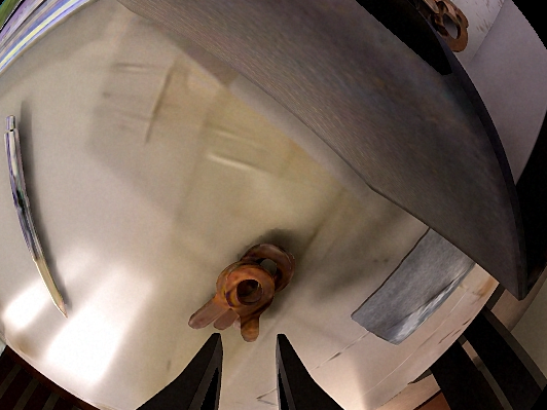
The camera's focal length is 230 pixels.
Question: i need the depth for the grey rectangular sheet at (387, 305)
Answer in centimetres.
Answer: 10.3cm.

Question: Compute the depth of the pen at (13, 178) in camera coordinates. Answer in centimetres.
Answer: 6.3cm.

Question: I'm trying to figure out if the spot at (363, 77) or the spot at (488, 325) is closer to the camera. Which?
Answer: The spot at (363, 77).

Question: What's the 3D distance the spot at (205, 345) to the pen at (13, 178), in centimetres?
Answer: 13.0cm.

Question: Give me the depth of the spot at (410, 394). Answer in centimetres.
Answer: 101.0cm.

